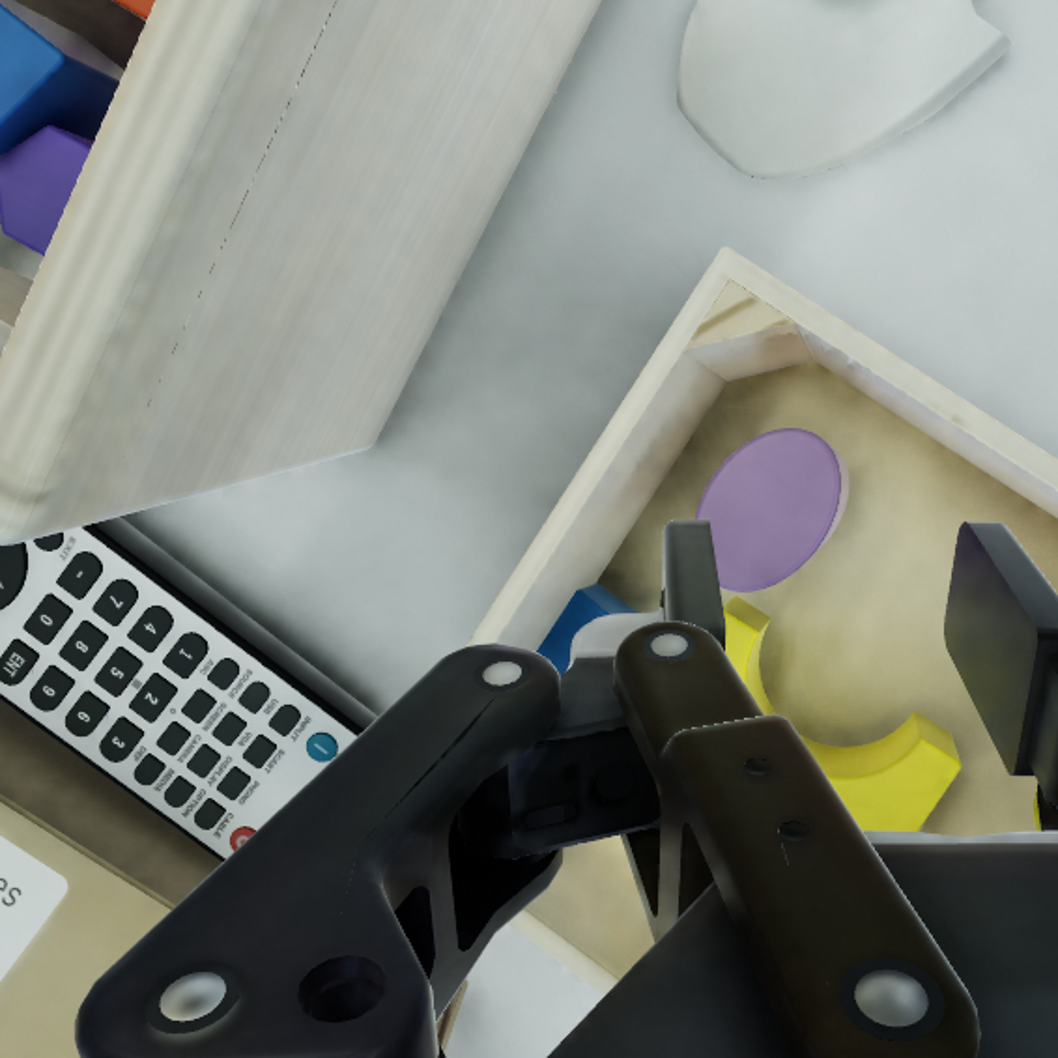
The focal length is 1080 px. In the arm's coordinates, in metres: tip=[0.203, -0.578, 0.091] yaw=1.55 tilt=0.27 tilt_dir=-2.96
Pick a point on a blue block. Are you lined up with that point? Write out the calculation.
Blue block: pixel (4, 53)
Where the gripper would land: (806, 538)
Error right in the image ~ -0.151 m
Error up in the image ~ 0.086 m
Image right, in the arm's axes = (cos(yaw), sin(yaw)) = (cos(1.55), sin(1.55)) = (0.021, 1.000)
Image up, in the arm's axes = (-sin(yaw), cos(yaw)) = (-1.000, 0.021)
Move = error right * image right + error up * image up = -0.151 * (0.021, 1.000) + 0.086 * (-1.000, 0.021) = (-0.089, -0.149) m
New position = tip + move = (0.203, -0.578) + (-0.089, -0.149) = (0.114, -0.727) m
Length of the move = sqrt((-0.089)**2 + (-0.149)**2) = 0.174 m
Lined up (within 0.02 m)? 0.174 >= 0.02, so no
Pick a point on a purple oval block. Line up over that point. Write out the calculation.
Purple oval block: pixel (797, 479)
Where the gripper would land: (806, 538)
Error right in the image ~ -0.002 m
Error up in the image ~ 0.011 m
Image right, in the arm's axes = (cos(yaw), sin(yaw)) = (cos(1.55), sin(1.55)) = (0.021, 1.000)
Image up, in the arm's axes = (-sin(yaw), cos(yaw)) = (-1.000, 0.021)
Move = error right * image right + error up * image up = -0.002 * (0.021, 1.000) + 0.011 * (-1.000, 0.021) = (-0.011, -0.002) m
New position = tip + move = (0.203, -0.578) + (-0.011, -0.002) = (0.192, -0.580) m
Length of the move = sqrt((-0.011)**2 + (-0.002)**2) = 0.011 m
Already lined up (within 0.02 m)? 0.011 < 0.02, so yes
